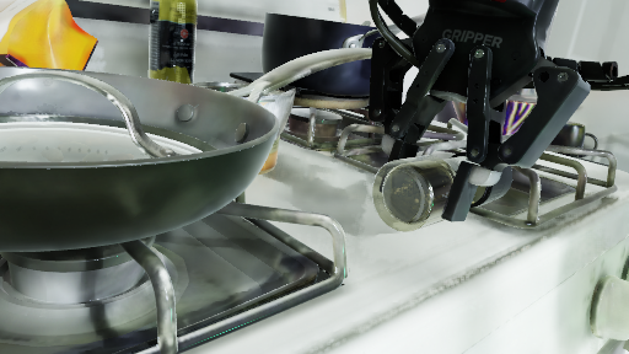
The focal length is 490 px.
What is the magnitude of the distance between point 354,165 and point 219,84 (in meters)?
0.152

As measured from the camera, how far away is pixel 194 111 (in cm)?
32.0

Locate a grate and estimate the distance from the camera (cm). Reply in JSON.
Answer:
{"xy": [580, 170], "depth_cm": 43.6}

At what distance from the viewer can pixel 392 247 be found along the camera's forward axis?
0.322m

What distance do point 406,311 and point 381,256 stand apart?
0.083 metres

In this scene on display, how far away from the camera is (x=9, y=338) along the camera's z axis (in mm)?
219

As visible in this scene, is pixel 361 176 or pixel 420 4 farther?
pixel 420 4

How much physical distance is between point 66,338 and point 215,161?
0.385 feet

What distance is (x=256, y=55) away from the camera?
0.798m

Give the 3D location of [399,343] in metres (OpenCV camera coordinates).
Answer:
(0.037, 0.072, 0.213)

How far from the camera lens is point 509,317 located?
291mm

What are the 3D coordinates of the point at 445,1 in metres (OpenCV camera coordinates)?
(0.077, -0.104, 0.291)

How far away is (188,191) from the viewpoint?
17.8 centimetres

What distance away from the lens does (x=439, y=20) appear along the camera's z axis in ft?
1.021

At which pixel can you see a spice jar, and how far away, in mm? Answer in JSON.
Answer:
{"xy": [419, 187], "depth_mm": 290}

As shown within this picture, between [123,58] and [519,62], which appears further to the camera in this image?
[123,58]

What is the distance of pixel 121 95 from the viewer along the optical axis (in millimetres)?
234

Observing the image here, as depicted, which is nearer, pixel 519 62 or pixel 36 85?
pixel 519 62

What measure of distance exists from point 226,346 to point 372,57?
21.8 cm
